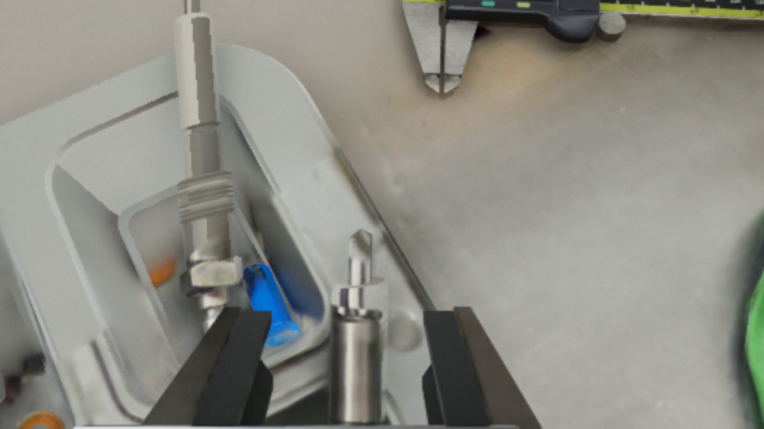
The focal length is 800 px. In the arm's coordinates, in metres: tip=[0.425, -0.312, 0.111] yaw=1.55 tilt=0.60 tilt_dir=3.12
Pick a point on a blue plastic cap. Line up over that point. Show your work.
Blue plastic cap: at (282, 328)
Spot straight below the gripper: (348, 363)
Error right in the picture: about -0.021 m
Error up in the picture: about 0.019 m
Picture right, in the arm's axes = (cos(yaw), sin(yaw)) = (cos(1.55), sin(1.55)) = (0.021, 1.000)
Picture up, in the arm's axes = (-sin(yaw), cos(yaw)) = (-1.000, 0.021)
Move = error right * picture right + error up * picture up = -0.021 * (0.021, 1.000) + 0.019 * (-1.000, 0.021) = (-0.019, -0.021) m
Goal = tip + move = (0.425, -0.312) + (-0.019, -0.021) = (0.406, -0.333) m
Distance to move = sqrt((-0.019)^2 + (-0.021)^2) = 0.028 m
Already lined up (within 0.02 m)? 0.028 >= 0.02, so no
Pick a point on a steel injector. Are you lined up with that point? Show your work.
Steel injector: at (365, 369)
Spot straight below the gripper: (348, 363)
Error right in the picture: about 0.005 m
Error up in the picture: about -0.001 m
Picture right, in the arm's axes = (cos(yaw), sin(yaw)) = (cos(1.55), sin(1.55)) = (0.021, 1.000)
Picture up, in the arm's axes = (-sin(yaw), cos(yaw)) = (-1.000, 0.021)
Move = error right * picture right + error up * picture up = 0.005 * (0.021, 1.000) + (-0.001) * (-1.000, 0.021) = (0.001, 0.005) m
Goal = tip + move = (0.425, -0.312) + (0.001, 0.005) = (0.426, -0.307) m
Distance to move = sqrt(0.001^2 + 0.005^2) = 0.005 m
Lined up (within 0.02 m)? 0.005 < 0.02, so yes
